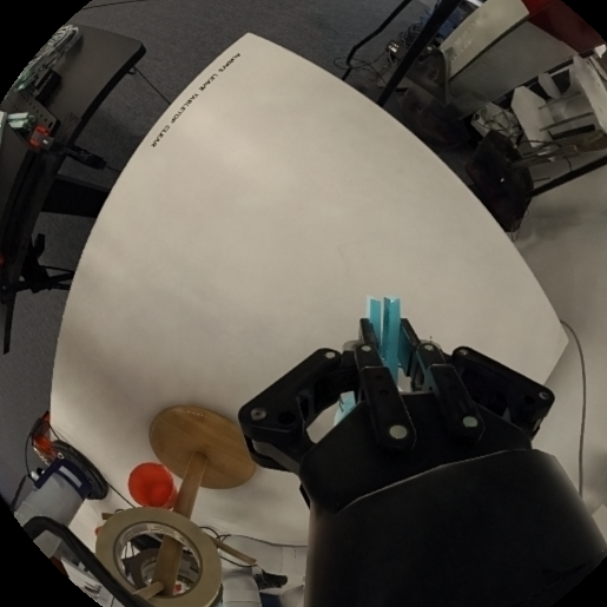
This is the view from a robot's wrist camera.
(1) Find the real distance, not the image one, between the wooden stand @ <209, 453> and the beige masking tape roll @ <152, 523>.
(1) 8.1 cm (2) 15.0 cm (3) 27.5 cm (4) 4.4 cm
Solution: 2
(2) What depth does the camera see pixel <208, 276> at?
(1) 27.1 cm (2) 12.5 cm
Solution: 1
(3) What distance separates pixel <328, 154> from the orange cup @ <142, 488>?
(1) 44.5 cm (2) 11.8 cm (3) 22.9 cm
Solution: 1
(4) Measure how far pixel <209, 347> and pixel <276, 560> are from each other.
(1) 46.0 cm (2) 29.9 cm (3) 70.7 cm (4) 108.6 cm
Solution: 1
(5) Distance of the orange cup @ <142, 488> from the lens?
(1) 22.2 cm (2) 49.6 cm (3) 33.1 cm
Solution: 1
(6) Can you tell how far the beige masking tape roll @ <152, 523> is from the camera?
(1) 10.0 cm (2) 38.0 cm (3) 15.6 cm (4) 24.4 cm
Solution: 3
